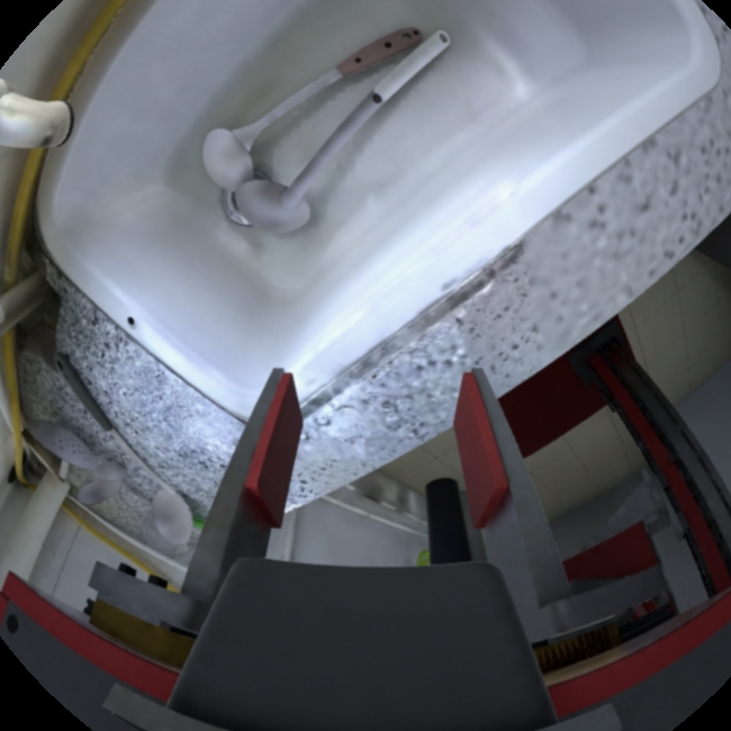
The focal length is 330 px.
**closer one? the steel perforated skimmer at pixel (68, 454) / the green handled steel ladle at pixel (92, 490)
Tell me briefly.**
The steel perforated skimmer is in front.

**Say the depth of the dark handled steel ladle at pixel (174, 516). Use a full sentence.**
The camera is 457 mm from the dark handled steel ladle at pixel (174, 516).

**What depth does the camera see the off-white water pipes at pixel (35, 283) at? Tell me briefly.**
It's 234 mm away.

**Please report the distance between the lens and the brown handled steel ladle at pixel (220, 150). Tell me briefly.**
The depth is 277 mm.

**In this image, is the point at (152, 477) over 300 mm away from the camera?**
yes

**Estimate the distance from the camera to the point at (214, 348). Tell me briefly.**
Looks like 304 mm.

